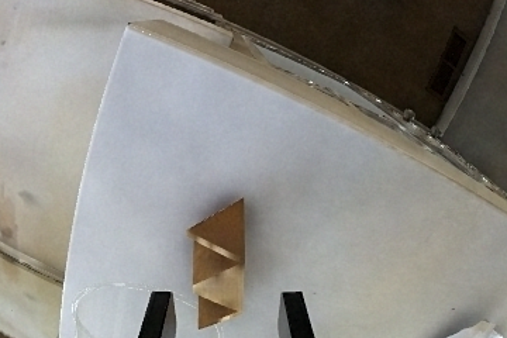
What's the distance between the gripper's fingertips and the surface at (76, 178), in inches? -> approximately 12.9 in
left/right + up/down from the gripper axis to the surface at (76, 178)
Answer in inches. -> left 7.6 in, down 2.2 in
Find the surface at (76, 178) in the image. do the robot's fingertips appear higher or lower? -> lower
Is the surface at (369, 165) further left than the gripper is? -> no
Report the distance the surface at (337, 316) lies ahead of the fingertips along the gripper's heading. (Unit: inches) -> approximately 1.6 in
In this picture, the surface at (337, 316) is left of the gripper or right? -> right
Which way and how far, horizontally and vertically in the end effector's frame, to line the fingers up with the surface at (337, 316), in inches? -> right 2.6 in, down 2.2 in
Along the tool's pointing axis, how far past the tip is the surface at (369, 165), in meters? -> approximately 0.026 m
